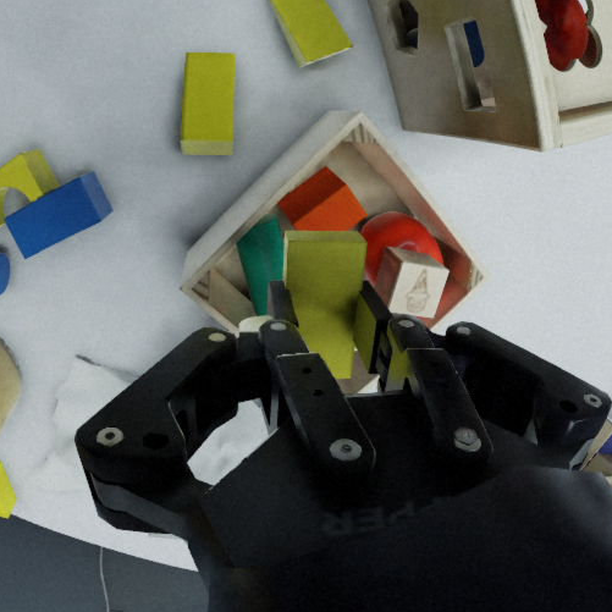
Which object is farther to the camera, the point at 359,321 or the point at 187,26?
the point at 187,26

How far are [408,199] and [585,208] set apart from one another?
0.193 meters

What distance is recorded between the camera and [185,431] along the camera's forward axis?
10.7cm

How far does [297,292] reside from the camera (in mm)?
161

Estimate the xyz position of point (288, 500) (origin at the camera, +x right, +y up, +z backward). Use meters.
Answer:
(-0.002, -0.035, -0.073)

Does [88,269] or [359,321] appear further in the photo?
[88,269]

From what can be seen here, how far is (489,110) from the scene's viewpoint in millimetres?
163

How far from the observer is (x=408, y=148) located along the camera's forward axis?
27.2cm

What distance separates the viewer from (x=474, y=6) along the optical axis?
135mm

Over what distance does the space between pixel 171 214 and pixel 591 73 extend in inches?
9.83

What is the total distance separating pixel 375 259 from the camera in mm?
253

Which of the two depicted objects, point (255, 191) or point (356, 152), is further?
point (356, 152)

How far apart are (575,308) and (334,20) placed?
332mm

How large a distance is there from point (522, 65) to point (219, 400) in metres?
0.156

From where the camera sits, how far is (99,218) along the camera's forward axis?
0.226 m

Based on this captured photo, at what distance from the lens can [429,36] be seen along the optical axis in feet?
0.589

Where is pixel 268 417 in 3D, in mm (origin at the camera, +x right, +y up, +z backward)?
(-11, -33, -124)
